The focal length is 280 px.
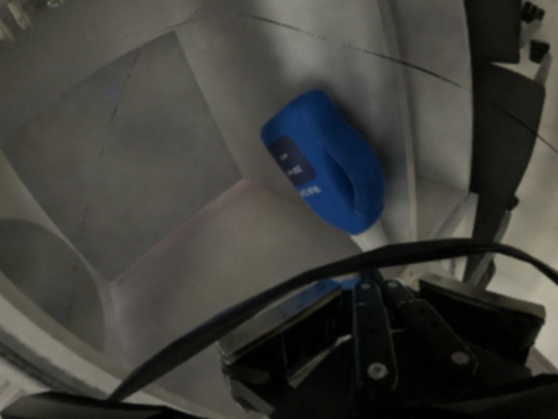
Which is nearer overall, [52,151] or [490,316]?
[490,316]

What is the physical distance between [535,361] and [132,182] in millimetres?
461

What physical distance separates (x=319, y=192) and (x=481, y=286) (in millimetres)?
663

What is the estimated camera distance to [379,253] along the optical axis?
0.059 meters

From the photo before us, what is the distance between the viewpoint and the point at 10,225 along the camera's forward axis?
0.387 feet

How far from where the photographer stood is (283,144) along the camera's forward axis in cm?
18.5

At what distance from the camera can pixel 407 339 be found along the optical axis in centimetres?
8.3

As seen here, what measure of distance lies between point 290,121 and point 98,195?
269mm

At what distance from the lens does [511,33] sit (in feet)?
0.510

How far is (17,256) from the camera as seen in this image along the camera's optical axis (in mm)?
106

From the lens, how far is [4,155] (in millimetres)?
212

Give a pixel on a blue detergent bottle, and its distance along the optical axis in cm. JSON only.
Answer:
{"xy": [294, 144], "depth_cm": 17.6}

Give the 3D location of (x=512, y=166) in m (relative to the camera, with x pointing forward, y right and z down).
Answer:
(0.225, 0.246, -0.050)

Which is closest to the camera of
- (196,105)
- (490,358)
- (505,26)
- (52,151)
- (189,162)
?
(490,358)

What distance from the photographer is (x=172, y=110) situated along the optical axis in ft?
1.063

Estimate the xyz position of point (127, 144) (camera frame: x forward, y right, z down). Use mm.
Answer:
(305, -185, -80)
